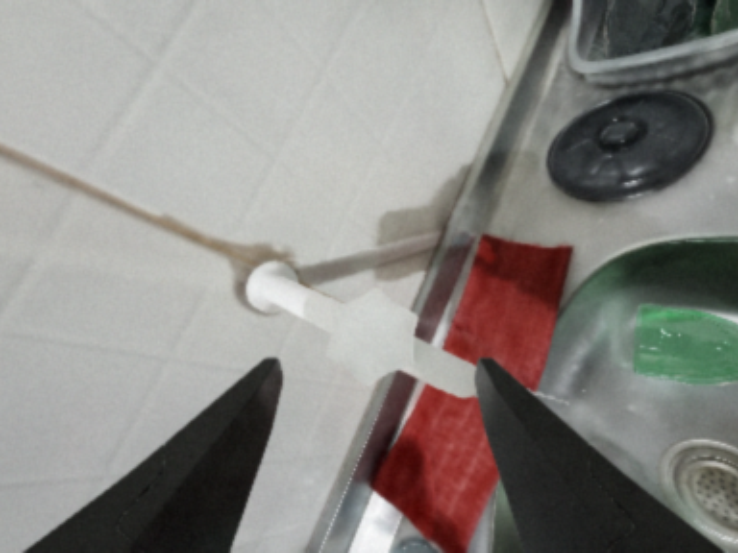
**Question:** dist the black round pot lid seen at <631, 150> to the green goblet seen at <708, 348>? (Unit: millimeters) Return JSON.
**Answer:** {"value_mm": 203}

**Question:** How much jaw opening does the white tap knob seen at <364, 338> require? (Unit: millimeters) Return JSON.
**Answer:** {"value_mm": 30}

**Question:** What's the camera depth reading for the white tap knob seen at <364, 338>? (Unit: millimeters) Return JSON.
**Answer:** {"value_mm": 87}

